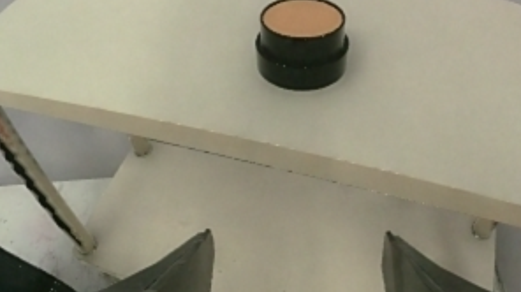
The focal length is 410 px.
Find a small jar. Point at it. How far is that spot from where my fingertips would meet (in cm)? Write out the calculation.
Where the fingertips would meet: at (296, 231), depth ≈ 14.4 cm
Small jar: at (315, 50), depth ≈ 17.3 cm
Ahead = object depth - fingertip depth = 17.3 - 14.4 = 2.9 cm
Right of the fingertips ≈ 0.7 cm
Down from the fingertips ≈ -7.7 cm
Straight-line distance = sqrt(ahead^2 + right^2 + down^2) = sqrt(2.9^2 + 0.7^2 + (-7.7)^2) = 8.3 cm
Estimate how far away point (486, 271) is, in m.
0.443
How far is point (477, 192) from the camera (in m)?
0.160
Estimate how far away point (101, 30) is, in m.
0.224
